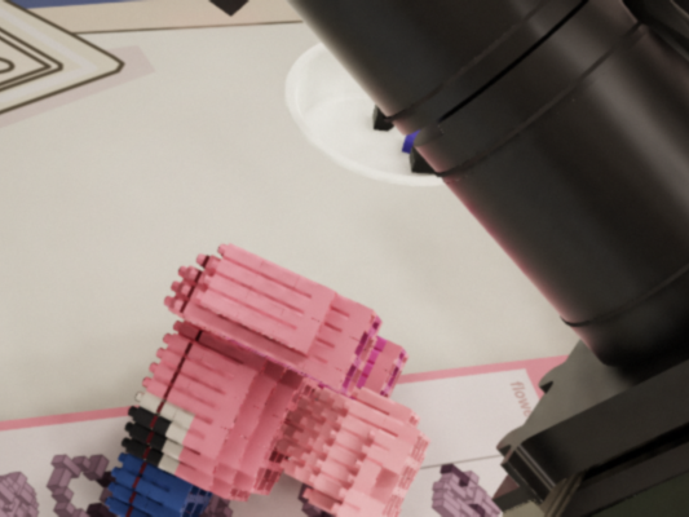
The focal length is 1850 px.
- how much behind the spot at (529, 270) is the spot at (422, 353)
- About 9.0 inches
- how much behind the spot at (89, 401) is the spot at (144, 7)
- About 5.2 inches
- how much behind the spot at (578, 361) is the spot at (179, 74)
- About 11.0 inches
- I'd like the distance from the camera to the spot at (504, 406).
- About 21.6 inches
